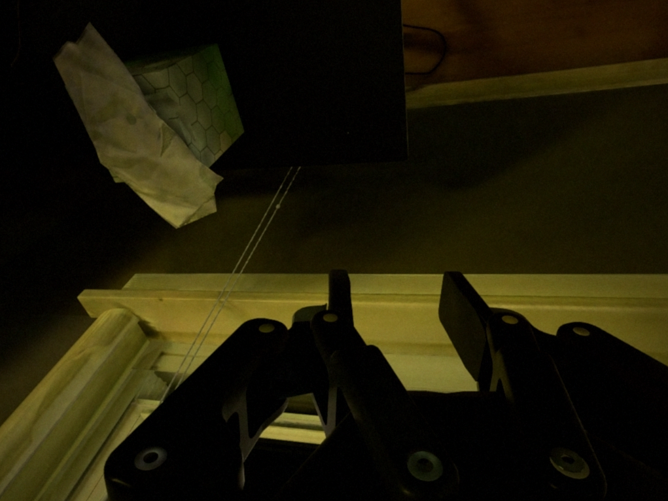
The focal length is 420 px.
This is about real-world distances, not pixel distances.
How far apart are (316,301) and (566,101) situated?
2.600ft

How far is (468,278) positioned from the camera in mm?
470

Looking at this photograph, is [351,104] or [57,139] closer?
[351,104]

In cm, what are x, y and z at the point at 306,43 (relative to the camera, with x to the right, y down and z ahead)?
(-3.1, -23.3, 46.8)

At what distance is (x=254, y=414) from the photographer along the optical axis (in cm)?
11.8

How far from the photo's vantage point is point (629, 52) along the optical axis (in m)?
0.96

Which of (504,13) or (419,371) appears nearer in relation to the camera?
(419,371)

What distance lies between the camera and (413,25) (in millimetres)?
1016

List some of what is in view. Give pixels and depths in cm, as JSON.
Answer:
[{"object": "crumpled tissue", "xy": [97, 94], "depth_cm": 40.3}]

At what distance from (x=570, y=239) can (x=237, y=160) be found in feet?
1.47

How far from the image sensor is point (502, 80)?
1028 mm

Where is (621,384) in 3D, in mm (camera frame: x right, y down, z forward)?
(79, 37, 115)

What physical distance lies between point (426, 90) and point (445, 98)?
7.1 centimetres

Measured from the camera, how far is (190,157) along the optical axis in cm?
42.9

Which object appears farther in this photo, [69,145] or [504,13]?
[69,145]

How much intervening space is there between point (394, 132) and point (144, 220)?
0.50 m

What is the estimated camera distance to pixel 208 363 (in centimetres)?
10.1

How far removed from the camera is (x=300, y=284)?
51.2 cm
